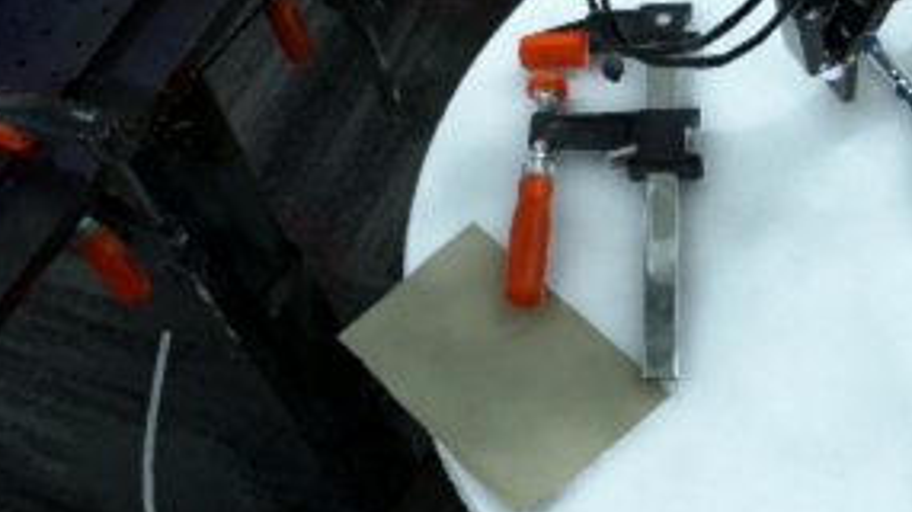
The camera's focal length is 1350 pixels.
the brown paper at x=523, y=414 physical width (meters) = 0.108
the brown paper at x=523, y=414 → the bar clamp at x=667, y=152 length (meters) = 0.177
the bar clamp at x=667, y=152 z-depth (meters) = 0.778
